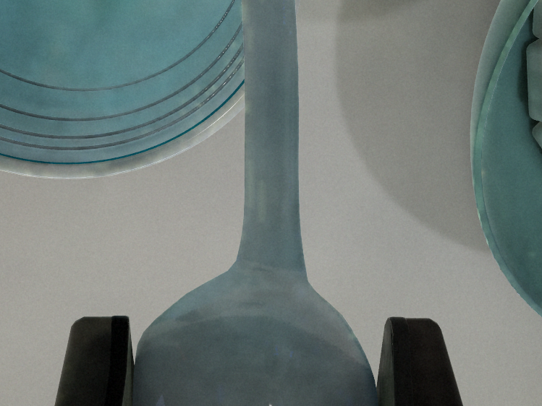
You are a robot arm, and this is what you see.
The distance between the lens and the plastic spoon at pixel 236,376 is one hundred sixteen millimetres.
Point 223,38 and the plastic spoon at pixel 236,376 sit about one hundred seventeen millimetres from each other.
Point 186,329 sits one hundred twenty-one millimetres from the camera.
Looking through the camera, point 271,209 is about one hundred thirty-four millimetres away.
A straight line from point 459,278 to point 186,329 would be two hundred sixty-eight millimetres long.
The range from the camera to point 459,278 is three hundred seventy-six millimetres.
Point 412,187 has a depth from the camera of three hundred fifty-four millimetres.
The distance between the lens and point 223,38 is two hundred nineteen millimetres.
